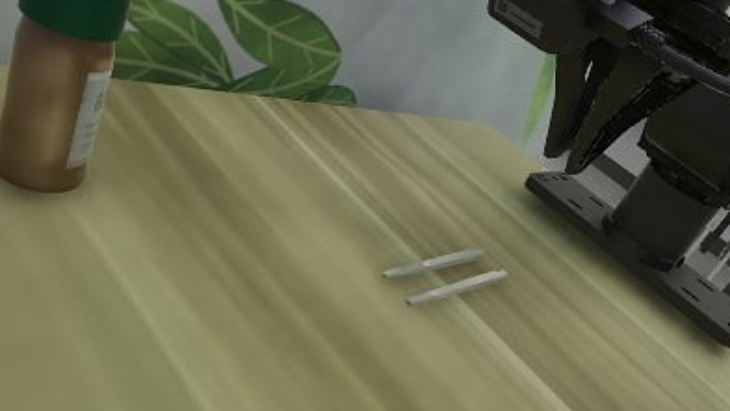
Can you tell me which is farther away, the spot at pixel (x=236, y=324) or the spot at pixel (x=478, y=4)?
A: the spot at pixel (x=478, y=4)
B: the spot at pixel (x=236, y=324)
A
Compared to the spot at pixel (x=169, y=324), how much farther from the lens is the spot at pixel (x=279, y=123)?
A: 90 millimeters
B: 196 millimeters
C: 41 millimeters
B
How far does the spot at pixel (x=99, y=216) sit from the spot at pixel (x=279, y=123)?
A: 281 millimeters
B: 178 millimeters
B
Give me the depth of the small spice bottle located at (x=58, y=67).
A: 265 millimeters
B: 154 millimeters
A
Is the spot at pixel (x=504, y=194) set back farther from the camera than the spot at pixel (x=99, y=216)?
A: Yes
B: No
A
